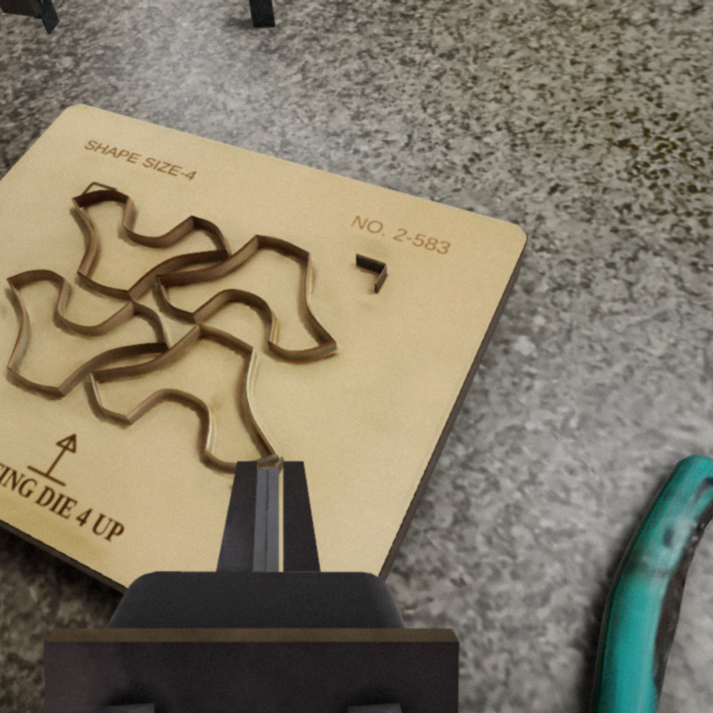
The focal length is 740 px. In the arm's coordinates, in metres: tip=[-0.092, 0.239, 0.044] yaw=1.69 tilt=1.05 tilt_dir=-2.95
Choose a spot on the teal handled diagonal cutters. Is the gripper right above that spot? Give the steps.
Teal handled diagonal cutters: at (653, 619)
Spot straight below the gripper: (301, 583)
Gap right in the image ≈ 0.092 m
Gap up in the image ≈ -0.010 m
Image right, in the arm's axes = (cos(yaw), sin(yaw)) = (cos(1.69), sin(1.69)) = (-0.119, 0.993)
Image up, in the arm's axes = (-sin(yaw), cos(yaw)) = (-0.993, -0.119)
Move = gap right * image right + gap up * image up = 0.092 * (-0.119, 0.993) + (-0.010) * (-0.993, -0.119) = (-0.001, 0.093) m
New position = tip + move = (-0.092, 0.239) + (-0.001, 0.093) = (-0.093, 0.332) m
Length of the move = sqrt((-0.001)^2 + 0.093^2) = 0.093 m
Lined up (within 0.02 m)? 0.093 >= 0.02, so no
